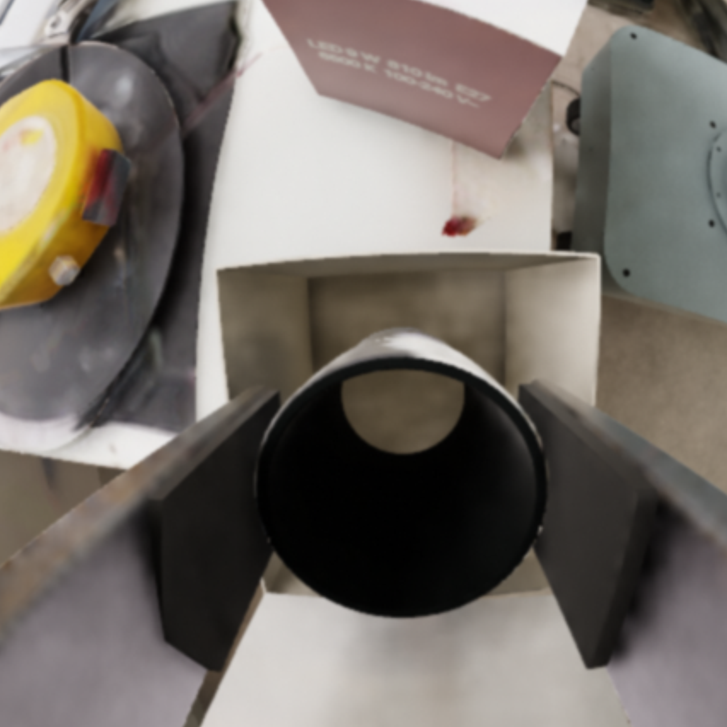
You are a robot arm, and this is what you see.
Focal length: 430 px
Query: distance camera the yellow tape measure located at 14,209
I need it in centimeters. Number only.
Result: 13.0
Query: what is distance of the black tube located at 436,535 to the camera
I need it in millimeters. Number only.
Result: 96
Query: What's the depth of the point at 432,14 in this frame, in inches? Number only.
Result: 3.2
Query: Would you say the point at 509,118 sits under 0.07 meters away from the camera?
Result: Nope.
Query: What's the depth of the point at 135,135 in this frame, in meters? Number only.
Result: 0.166
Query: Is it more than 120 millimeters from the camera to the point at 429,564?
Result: Nope.
